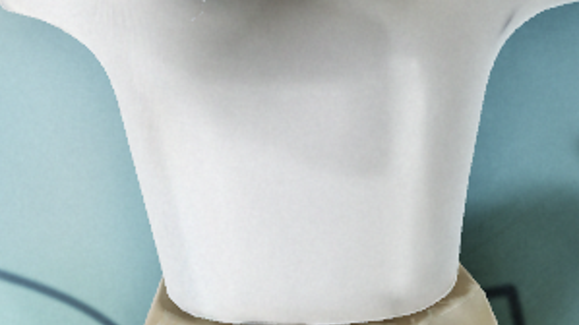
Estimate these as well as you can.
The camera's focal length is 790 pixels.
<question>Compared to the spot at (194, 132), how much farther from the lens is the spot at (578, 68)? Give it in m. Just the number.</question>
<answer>0.035</answer>
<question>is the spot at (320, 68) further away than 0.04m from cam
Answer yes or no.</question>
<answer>yes</answer>
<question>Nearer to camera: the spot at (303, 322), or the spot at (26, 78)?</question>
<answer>spot at (303, 322)</answer>
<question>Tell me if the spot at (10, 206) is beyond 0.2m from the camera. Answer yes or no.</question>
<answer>no</answer>
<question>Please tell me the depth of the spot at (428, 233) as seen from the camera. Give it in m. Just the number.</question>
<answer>0.100</answer>
